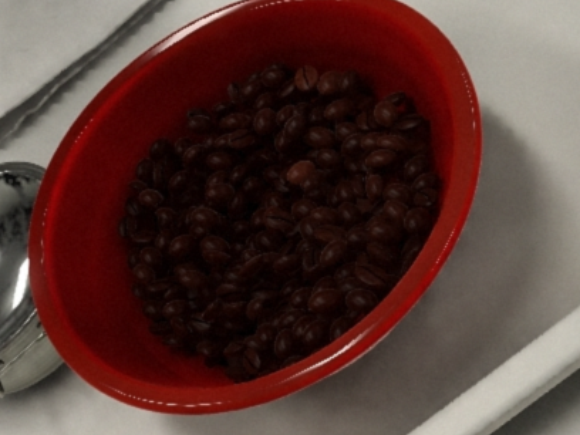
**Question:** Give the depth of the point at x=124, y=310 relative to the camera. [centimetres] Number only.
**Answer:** 32.4

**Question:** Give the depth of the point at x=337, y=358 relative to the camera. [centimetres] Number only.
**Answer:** 24.2

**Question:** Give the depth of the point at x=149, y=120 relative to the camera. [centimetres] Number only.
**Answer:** 34.9

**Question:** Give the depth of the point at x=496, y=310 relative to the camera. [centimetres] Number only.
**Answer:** 29.4

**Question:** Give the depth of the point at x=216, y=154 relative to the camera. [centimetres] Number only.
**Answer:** 33.7

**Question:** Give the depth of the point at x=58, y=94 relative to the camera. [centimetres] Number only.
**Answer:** 45.3

